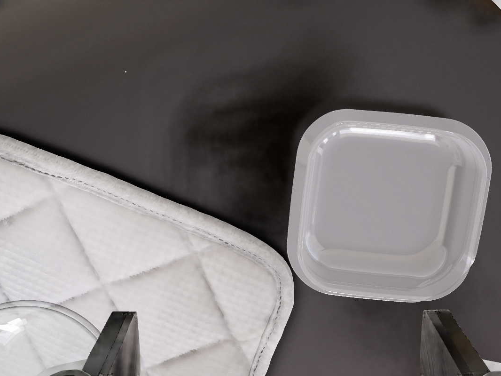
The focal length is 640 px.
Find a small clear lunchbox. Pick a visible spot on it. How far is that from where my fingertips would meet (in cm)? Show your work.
Where the fingertips would meet: pixel (279, 320), depth ≈ 20.3 cm
Small clear lunchbox: pixel (411, 244), depth ≈ 33.5 cm
Ahead = object depth - fingertip depth = 33.5 - 20.3 = 13.2 cm
Right of the fingertips ≈ 7.4 cm
Down from the fingertips ≈ -1.3 cm
Distance = √(ahead² + right² + down²) = √(13.2² + 7.4² + (-1.3)²) = 15.2 cm
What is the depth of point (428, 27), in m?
0.31
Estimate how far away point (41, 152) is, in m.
0.32
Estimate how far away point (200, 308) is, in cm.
33.6
